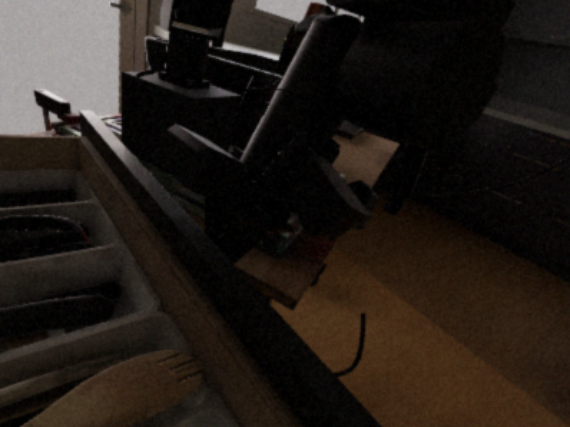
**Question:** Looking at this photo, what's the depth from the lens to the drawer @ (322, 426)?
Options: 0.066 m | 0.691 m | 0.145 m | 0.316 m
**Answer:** 0.145 m

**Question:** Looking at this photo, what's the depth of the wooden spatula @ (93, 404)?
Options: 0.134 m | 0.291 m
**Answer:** 0.134 m

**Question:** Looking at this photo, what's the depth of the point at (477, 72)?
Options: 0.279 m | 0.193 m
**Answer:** 0.193 m

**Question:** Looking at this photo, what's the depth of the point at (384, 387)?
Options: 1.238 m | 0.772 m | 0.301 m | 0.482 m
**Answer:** 1.238 m

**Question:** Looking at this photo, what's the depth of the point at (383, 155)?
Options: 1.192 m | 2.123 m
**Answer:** 1.192 m

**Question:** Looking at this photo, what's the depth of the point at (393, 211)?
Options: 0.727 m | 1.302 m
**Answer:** 0.727 m

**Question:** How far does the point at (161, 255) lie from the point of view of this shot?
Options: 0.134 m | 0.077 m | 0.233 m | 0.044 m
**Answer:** 0.233 m

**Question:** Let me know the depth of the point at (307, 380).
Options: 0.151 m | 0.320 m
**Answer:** 0.151 m

